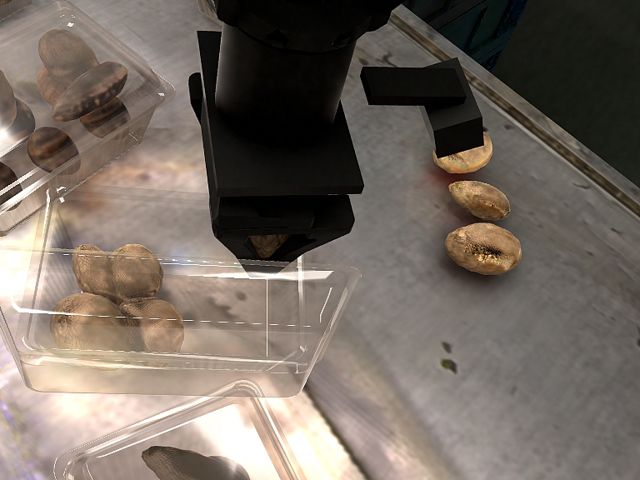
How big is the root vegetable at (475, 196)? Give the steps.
Physical size ≈ 4.9 cm
Edges: (449, 185), (509, 212)
Size in pixels = √((509 − 449)² + (212 − 185)²) = 66 px
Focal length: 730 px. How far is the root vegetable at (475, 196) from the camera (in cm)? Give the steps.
Distance = focal length × physical size ÷ size in pixels = 730 × 4.9 ÷ 66 = 54.2 cm
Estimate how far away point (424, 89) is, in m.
0.35
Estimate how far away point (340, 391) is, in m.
0.47
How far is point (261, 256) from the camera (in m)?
0.40
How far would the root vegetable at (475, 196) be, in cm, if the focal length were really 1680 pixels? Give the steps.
Distance = focal length × physical size ÷ size in pixels = 1680 × 4.9 ÷ 66 = 124.7 cm
